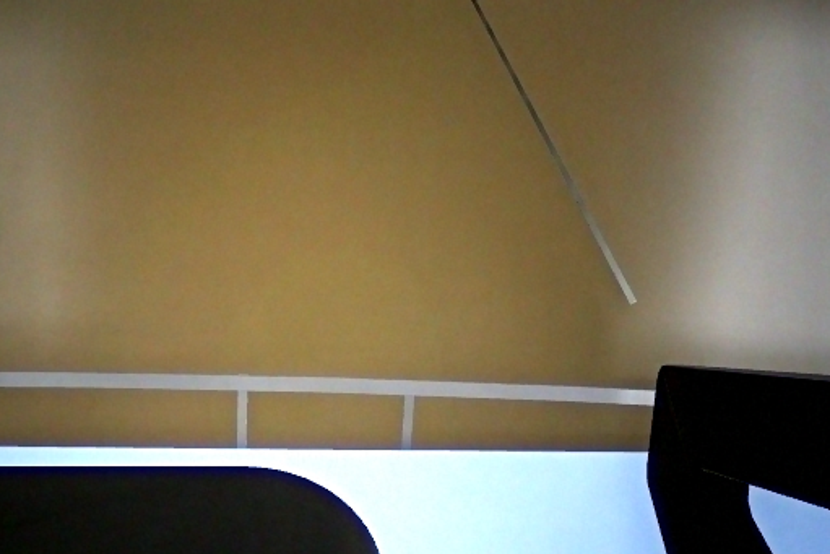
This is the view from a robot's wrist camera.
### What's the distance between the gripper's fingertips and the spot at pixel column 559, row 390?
34 mm

